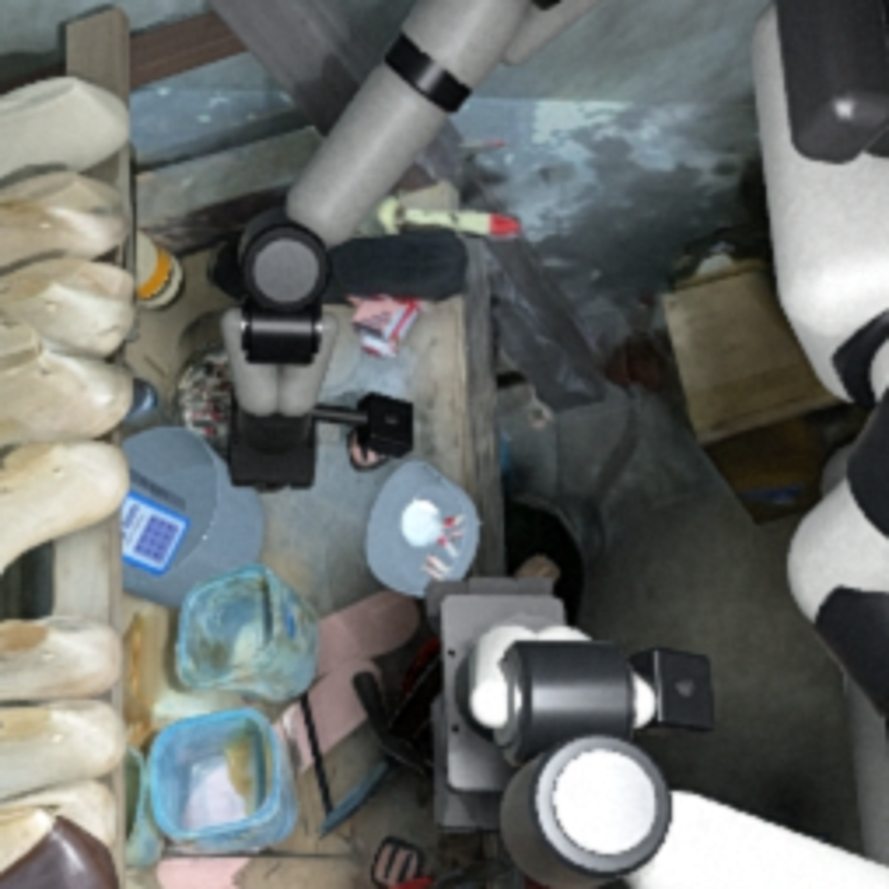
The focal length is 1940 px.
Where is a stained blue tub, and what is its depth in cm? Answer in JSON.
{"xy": [218, 624], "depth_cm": 164.5}
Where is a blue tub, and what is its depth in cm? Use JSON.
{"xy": [222, 785], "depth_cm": 161.5}
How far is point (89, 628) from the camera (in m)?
1.368
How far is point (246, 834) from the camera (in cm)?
152.9
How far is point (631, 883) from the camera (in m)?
0.851
